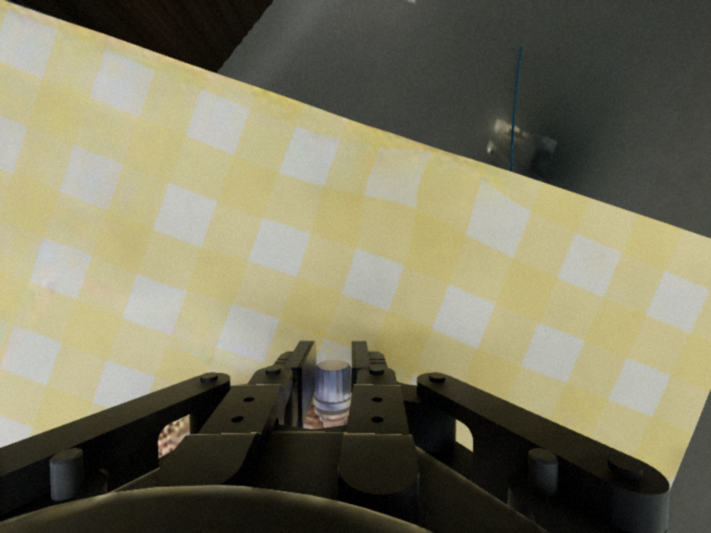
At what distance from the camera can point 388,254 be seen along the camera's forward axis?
7.44 inches

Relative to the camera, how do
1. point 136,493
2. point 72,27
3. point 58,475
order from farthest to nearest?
point 72,27 > point 58,475 > point 136,493

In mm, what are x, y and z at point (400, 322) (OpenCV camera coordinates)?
(26, 32, 191)

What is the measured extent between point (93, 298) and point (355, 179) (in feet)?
0.53

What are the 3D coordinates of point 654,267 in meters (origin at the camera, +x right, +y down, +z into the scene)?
(0.169, 0.001, 0.190)

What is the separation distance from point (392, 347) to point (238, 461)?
14.7cm

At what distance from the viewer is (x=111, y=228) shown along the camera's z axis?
0.615ft

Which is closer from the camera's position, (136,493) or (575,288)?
(136,493)

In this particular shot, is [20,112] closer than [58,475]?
No

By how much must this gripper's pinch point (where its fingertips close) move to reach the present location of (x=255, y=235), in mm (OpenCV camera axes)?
(-46, -61, 43)

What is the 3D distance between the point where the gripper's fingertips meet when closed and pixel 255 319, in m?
0.07

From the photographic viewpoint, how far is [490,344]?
0.19m

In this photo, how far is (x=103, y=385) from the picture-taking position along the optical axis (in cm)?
19.3

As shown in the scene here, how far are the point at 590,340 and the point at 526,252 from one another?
0.207 ft

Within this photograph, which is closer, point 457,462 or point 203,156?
point 457,462

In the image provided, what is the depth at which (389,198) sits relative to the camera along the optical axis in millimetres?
187

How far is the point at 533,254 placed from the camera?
0.622ft

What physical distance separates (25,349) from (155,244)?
96 mm

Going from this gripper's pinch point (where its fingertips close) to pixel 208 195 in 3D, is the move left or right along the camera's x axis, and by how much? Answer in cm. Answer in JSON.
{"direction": "left", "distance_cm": 7.2}

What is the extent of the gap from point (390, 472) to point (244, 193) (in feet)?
0.55

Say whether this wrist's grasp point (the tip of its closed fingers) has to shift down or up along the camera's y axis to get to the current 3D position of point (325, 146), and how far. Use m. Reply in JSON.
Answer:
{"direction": "up", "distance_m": 0.110}

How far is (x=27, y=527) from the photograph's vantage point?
1.8 cm

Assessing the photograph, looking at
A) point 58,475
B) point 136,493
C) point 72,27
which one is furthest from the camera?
point 72,27

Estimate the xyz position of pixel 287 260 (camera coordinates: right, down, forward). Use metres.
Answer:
(-0.038, -0.003, 0.189)

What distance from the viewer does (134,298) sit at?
19.0 centimetres

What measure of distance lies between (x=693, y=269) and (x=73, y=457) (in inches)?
10.95

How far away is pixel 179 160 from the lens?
0.608 feet
